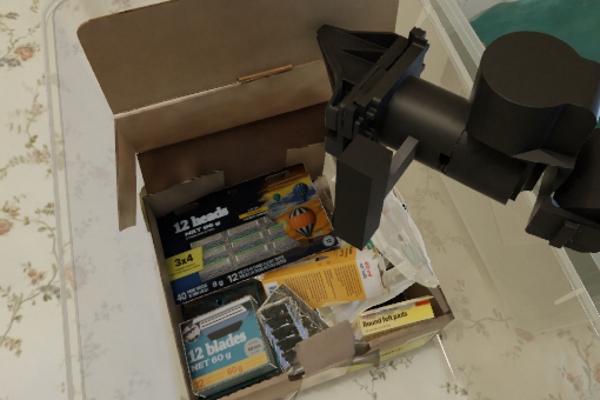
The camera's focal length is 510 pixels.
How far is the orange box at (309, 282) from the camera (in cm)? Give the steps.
Actual size ≈ 13.9 cm
Endpoints: (266, 292), (385, 267)
Size in pixels = sqrt((385 - 266)^2 + (292 - 267)^2) = 122 px
Distance from the camera = focal length * actual size / size in pixels = 510 * 13.9 / 122 = 58.1 cm
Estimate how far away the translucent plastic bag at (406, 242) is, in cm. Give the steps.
Actual size ≈ 4.7 cm
Endpoints: (385, 257), (420, 234)
Size in pixels = sqrt((420 - 385)^2 + (257 - 234)^2) = 42 px
Distance from the camera = focal length * actual size / size in pixels = 510 * 4.7 / 42 = 57.1 cm
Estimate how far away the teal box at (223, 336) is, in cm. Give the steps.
Actual size ≈ 10.7 cm
Endpoints: (212, 298), (239, 388)
Size in pixels = sqrt((239 - 212)^2 + (388 - 298)^2) = 94 px
Distance from the camera = focal length * actual size / size in pixels = 510 * 10.7 / 94 = 58.1 cm
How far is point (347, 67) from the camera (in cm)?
40.9
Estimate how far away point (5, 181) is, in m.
0.66
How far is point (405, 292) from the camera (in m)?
0.66
